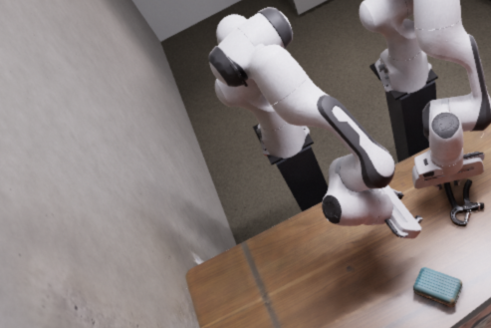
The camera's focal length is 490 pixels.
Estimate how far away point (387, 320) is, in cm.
138.0
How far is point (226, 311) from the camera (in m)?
1.526
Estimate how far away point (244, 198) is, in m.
2.827
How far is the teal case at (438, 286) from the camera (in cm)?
128.9
